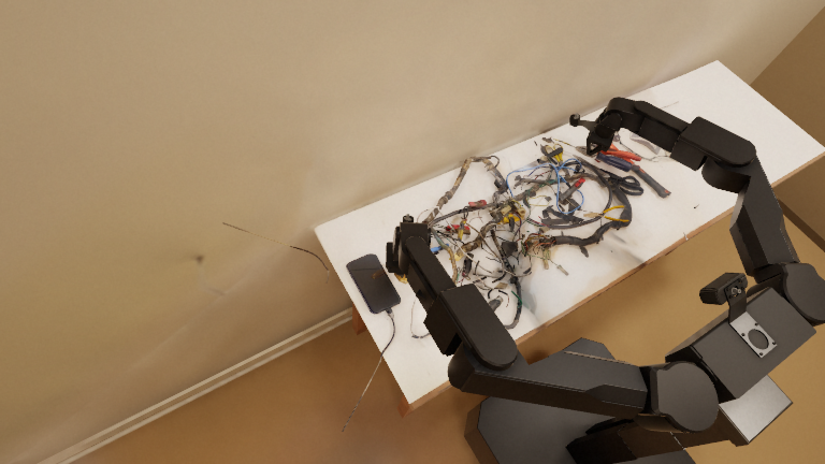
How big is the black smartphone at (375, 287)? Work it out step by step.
True size ≈ 15.7 cm
Endpoints: (359, 257), (387, 309)
Size in the image = √((387 - 359)² + (309 - 257)²) = 59 px
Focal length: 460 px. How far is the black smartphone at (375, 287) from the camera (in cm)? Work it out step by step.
Distance = focal length × true size / size in the image = 460 × 15.7 / 59 = 122.4 cm
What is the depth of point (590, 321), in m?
2.102
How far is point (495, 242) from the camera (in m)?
1.281
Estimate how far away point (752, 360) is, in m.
0.858
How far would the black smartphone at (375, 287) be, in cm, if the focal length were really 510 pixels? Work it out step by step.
Distance = focal length × true size / size in the image = 510 × 15.7 / 59 = 135.7 cm
